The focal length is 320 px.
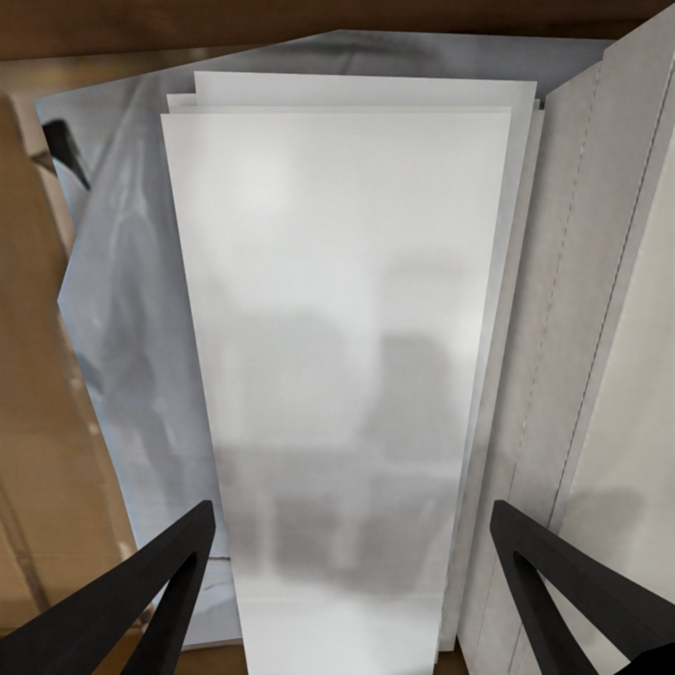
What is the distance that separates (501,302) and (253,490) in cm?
12.0

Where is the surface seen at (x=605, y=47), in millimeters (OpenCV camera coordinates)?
(86, -93, 102)

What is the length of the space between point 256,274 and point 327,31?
3.47 inches

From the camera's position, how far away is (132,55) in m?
0.113

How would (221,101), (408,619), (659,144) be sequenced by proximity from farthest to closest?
1. (408,619)
2. (221,101)
3. (659,144)

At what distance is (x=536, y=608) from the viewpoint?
0.090 metres

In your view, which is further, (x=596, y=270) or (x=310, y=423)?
(x=310, y=423)

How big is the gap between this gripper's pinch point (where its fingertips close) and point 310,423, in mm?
35

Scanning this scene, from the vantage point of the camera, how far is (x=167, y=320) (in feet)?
0.404

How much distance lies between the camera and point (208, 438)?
0.454 ft

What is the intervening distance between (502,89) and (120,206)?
0.127 meters

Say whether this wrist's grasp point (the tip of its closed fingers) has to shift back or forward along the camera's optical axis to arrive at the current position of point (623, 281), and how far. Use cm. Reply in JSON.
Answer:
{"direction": "back", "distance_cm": 3.8}

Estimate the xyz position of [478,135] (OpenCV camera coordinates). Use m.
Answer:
(0.040, -0.057, 0.089)

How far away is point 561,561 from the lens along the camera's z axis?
0.079 metres

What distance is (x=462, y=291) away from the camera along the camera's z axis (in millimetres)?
103

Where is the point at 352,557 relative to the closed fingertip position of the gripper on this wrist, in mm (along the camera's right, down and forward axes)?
(1, 35, 27)

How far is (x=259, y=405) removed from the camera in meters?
0.115

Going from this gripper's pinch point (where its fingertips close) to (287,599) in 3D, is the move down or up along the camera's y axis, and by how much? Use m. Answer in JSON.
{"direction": "down", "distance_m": 0.059}

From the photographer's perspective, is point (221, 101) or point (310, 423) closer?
point (221, 101)

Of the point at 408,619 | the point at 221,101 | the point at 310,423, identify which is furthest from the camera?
the point at 408,619

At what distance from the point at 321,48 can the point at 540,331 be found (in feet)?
0.378

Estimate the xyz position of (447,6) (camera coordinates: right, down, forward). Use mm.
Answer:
(35, -105, 100)

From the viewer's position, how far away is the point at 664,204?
68mm

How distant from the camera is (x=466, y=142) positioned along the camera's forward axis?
0.295 ft

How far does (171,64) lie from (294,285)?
3.70 inches

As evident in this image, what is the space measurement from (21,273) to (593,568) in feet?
0.724

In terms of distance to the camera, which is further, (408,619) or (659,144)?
(408,619)
